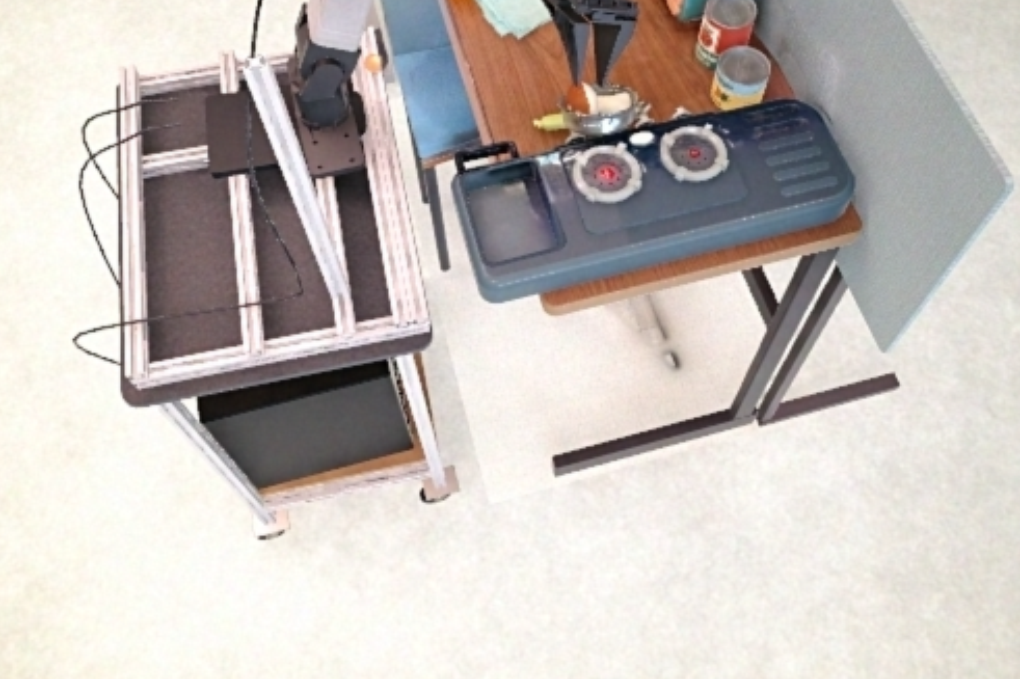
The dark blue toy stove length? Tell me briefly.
The estimate for the length of the dark blue toy stove is 0.470 m.
